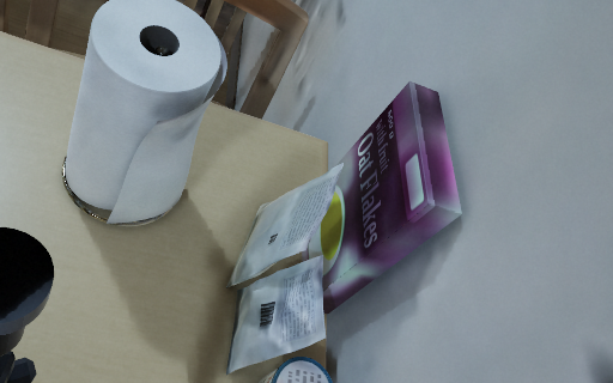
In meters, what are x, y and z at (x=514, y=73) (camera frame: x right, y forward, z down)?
(0.228, 0.607, -0.129)

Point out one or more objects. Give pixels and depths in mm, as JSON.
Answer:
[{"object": "white plastic bag", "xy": [297, 301], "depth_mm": 680}, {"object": "white paper towel roll", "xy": [177, 72], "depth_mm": 579}]

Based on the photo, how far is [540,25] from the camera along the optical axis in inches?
23.11

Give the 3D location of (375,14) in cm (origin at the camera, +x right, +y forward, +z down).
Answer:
(12.3, 99.1, -31.7)

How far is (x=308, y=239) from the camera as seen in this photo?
26.33 inches

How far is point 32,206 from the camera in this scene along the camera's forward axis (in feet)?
2.406

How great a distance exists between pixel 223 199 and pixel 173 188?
12.8 cm

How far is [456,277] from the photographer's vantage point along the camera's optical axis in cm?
61.1

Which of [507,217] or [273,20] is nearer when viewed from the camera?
[507,217]

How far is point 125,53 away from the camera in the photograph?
56.2cm

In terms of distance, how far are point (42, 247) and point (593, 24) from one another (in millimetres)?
521

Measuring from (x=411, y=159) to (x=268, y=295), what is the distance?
0.257 m

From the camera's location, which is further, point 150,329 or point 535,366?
point 150,329

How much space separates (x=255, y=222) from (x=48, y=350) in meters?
0.338

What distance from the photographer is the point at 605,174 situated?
0.468 meters

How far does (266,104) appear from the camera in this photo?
1173 mm

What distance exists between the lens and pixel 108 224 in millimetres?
767

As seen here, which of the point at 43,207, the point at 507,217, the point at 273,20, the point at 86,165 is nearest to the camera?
the point at 507,217
